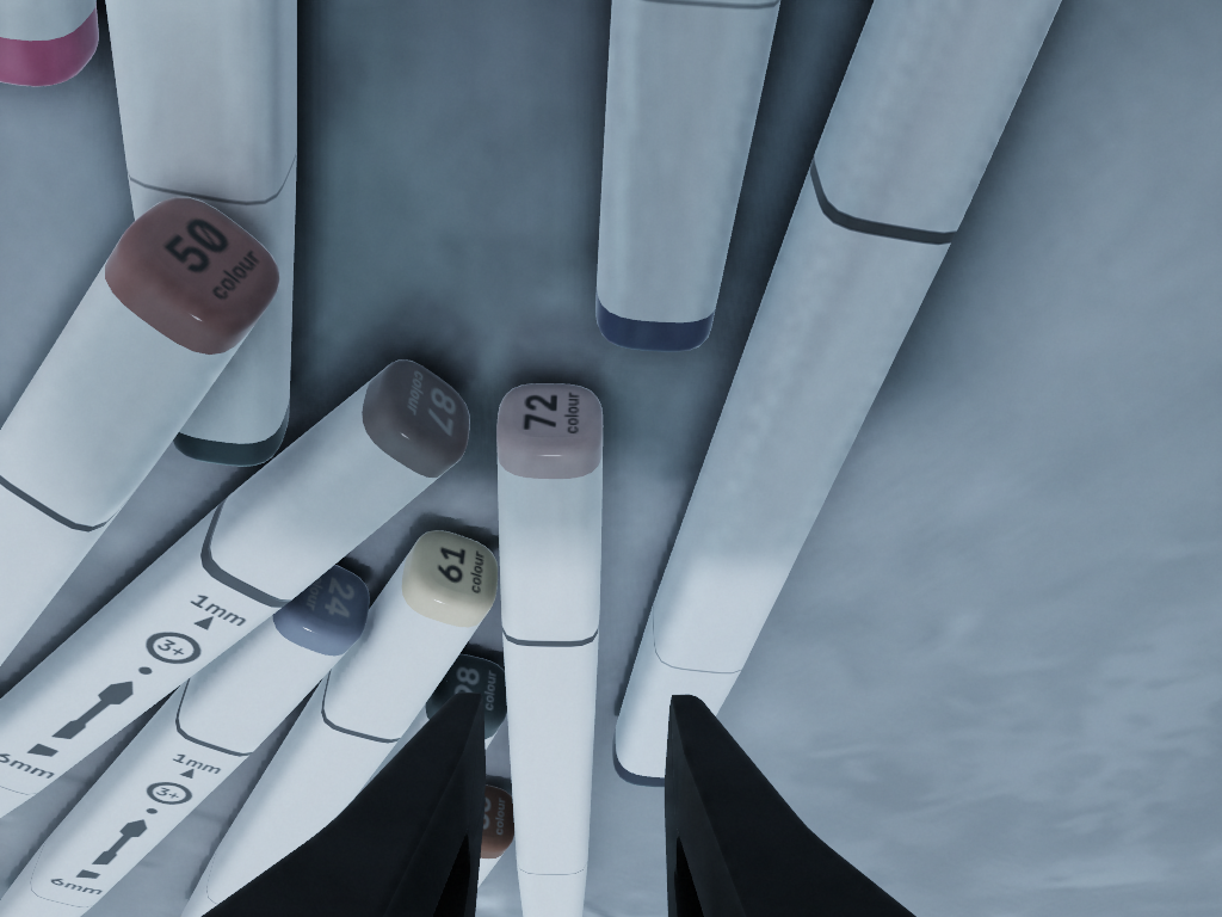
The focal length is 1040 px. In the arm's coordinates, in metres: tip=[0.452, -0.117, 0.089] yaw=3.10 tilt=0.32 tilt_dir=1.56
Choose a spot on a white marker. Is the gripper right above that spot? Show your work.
White marker: pixel (143, 769)
Spot straight below the gripper: (579, 546)
Error right in the picture ≈ -0.073 m
Error up in the picture ≈ -0.060 m
Picture right, in the arm's axes = (cos(yaw), sin(yaw)) = (cos(3.10), sin(3.10)) = (-0.999, 0.042)
Picture up, in the arm's axes = (-sin(yaw), cos(yaw)) = (-0.042, -0.999)
Move = error right × picture right + error up × picture up = -0.073 × (-0.999, 0.042) + (-0.060) × (-0.042, -0.999) = (0.075, 0.057) m
New position = tip + move = (0.452, -0.117) + (0.075, 0.057) = (0.527, -0.060) m
Distance to move = √(0.075² + 0.057²) = 0.094 m
Lined up (within 0.02 m)? 0.094 ≥ 0.02, so no
